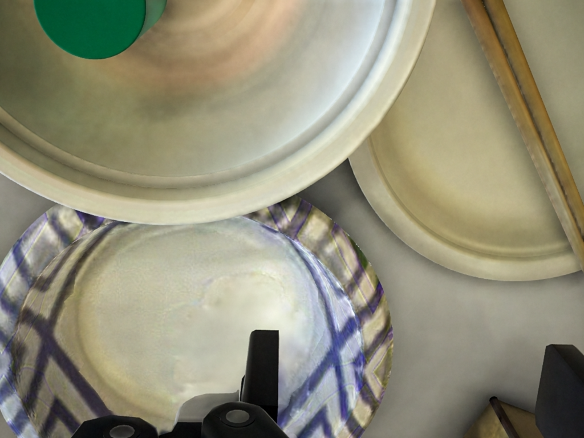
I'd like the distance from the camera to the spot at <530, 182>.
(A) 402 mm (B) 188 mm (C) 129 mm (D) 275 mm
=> D
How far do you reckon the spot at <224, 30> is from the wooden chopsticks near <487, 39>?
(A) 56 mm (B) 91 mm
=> B
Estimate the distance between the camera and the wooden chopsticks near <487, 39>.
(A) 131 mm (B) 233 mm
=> B
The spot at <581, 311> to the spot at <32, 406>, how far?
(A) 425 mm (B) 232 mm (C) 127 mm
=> B
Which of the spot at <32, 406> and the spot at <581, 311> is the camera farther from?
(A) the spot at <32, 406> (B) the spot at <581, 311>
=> B
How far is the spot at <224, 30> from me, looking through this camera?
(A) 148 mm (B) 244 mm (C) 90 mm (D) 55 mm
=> B
